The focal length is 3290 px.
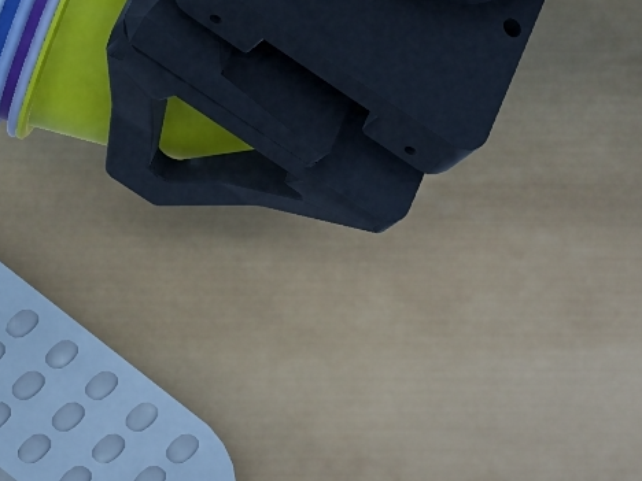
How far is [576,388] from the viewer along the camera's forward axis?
2.538 feet

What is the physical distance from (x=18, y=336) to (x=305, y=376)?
0.234 ft

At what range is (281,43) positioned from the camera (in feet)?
1.99

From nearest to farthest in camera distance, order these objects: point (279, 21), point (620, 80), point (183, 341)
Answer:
1. point (279, 21)
2. point (183, 341)
3. point (620, 80)

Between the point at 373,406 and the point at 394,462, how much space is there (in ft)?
0.05

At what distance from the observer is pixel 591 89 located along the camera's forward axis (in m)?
0.82

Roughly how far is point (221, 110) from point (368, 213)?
1.40 inches

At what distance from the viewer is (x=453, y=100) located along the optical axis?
61.7cm

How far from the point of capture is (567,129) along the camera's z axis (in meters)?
0.81

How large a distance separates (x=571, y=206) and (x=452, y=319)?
4.6 cm

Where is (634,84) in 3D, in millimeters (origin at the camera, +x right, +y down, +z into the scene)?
(79, -39, 824)

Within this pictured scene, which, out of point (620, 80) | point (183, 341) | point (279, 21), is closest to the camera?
point (279, 21)

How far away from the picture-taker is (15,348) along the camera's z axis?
0.74 metres

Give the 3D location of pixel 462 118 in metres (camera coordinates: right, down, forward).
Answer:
(0.027, -0.023, 0.616)

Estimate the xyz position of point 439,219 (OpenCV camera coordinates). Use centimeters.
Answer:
(2.9, -0.5, 79.7)

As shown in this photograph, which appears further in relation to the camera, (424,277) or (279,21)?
(424,277)

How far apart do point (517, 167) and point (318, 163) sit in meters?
0.18

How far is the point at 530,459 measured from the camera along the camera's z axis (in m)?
0.76

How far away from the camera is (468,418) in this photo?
767mm

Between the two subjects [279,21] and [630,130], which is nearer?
[279,21]

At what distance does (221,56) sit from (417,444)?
17.1 cm

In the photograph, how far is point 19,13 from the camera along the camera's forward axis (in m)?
0.67

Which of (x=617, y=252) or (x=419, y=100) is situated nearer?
(x=419, y=100)
